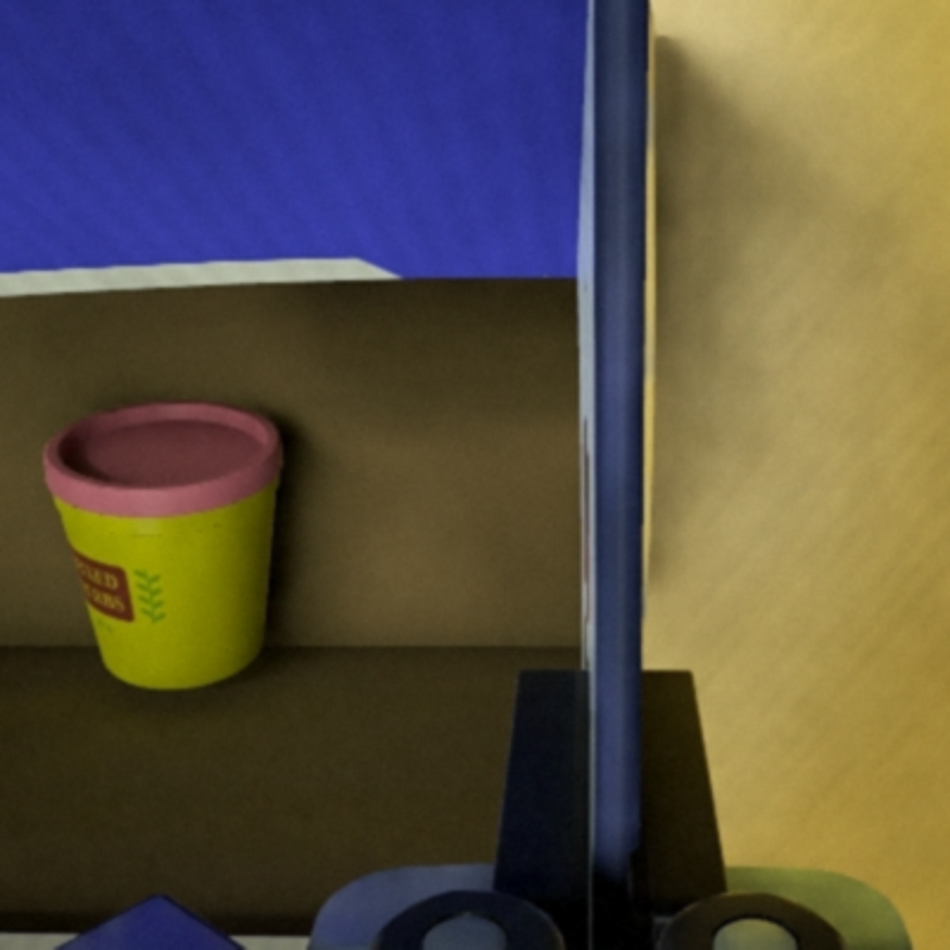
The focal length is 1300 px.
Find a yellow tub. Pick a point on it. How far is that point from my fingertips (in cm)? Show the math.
Where the fingertips would meet: pixel (602, 767), depth: about 12.5 cm
Yellow tub: pixel (210, 571), depth: about 29.0 cm
Forward = object depth - fingertip depth = 29.0 - 12.5 = 16.5 cm
Right of the fingertips: about -8.6 cm
Down from the fingertips: about -0.7 cm
Straight-line distance = sqrt(forward^2 + right^2 + down^2) = sqrt(16.5^2 + (-8.6)^2 + (-0.7)^2) = 18.6 cm
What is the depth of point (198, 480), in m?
0.278
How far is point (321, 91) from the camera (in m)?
0.114
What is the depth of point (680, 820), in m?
0.096
